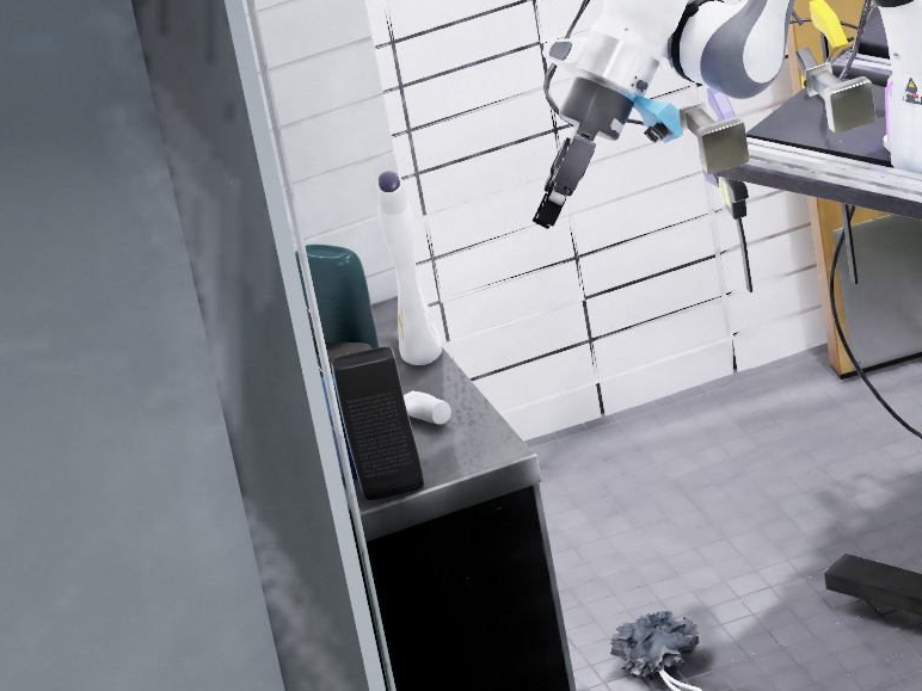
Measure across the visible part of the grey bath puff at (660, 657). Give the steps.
Physical size: about 9.9 cm
Endpoints: (651, 680), (677, 619)
Apparent size = sqrt((677 - 651)^2 + (680 - 619)^2) = 66 px
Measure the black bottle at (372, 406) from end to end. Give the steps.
Physical size: about 14.7 cm
Endpoints: (360, 352), (390, 478)
Apparent size = sqrt((390 - 360)^2 + (478 - 352)^2) = 130 px
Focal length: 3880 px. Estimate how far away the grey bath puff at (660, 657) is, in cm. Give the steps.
Depth = focal length * physical size / apparent size = 3880 * 9.9 / 66 = 582.0 cm
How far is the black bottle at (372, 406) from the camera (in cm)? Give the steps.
Depth = focal length * physical size / apparent size = 3880 * 14.7 / 130 = 438.7 cm
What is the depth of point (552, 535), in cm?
596.1
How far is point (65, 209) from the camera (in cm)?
446.1
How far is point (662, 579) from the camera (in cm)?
569.6
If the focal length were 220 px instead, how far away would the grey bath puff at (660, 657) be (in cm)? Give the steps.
Depth = focal length * physical size / apparent size = 220 * 9.9 / 66 = 33.0 cm
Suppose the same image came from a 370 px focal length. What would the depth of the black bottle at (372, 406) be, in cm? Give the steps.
Depth = focal length * physical size / apparent size = 370 * 14.7 / 130 = 41.8 cm
